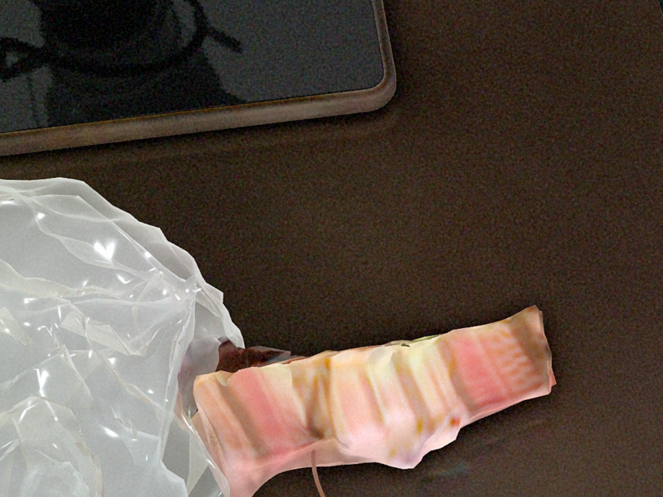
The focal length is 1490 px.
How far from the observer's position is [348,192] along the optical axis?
1.805ft

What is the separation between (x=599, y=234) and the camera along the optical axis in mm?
537

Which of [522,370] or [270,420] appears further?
[522,370]

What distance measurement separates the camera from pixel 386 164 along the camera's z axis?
55.6 cm

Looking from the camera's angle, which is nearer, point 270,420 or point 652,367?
point 270,420

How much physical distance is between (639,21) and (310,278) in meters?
0.17

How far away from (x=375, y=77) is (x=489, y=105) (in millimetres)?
45

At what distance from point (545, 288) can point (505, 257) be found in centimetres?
1.8

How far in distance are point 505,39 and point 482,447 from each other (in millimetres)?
174

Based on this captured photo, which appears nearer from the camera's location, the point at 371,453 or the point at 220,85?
the point at 371,453

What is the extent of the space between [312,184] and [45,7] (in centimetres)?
13.2

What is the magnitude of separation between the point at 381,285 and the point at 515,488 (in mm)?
88

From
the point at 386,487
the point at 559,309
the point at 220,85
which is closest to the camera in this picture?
the point at 386,487

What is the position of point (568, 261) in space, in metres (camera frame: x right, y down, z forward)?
(0.084, 0.004, 0.532)

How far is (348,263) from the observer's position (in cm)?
53.4

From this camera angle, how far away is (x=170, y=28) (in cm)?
58.0

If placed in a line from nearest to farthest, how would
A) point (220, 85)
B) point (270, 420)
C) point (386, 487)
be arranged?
1. point (270, 420)
2. point (386, 487)
3. point (220, 85)

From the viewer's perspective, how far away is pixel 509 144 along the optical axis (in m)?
0.56

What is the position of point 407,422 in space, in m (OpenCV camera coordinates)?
(0.025, 0.056, 0.485)

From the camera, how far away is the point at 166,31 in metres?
0.58

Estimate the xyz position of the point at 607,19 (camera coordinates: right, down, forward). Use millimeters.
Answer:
(109, -90, 590)

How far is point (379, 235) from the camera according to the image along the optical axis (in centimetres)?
54.0

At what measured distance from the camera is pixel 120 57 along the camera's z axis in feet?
1.88
